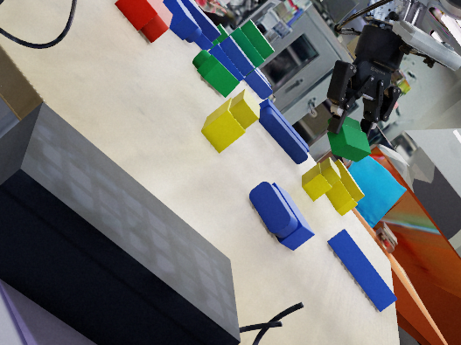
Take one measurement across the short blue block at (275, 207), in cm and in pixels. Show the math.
Real span ≈ 8.3 cm
Edges: (260, 183), (300, 245)
Span in the image = sqrt((300 - 260)^2 + (245 - 183)^2) = 74 px
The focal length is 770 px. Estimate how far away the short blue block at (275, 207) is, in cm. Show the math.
Depth = focal length * real span / span in the image = 770 * 8.3 / 74 = 86.4 cm
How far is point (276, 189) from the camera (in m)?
0.838
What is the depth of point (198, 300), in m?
0.357
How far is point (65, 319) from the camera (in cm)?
33.5
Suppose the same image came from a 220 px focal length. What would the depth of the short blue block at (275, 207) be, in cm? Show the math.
Depth = focal length * real span / span in the image = 220 * 8.3 / 74 = 24.7 cm
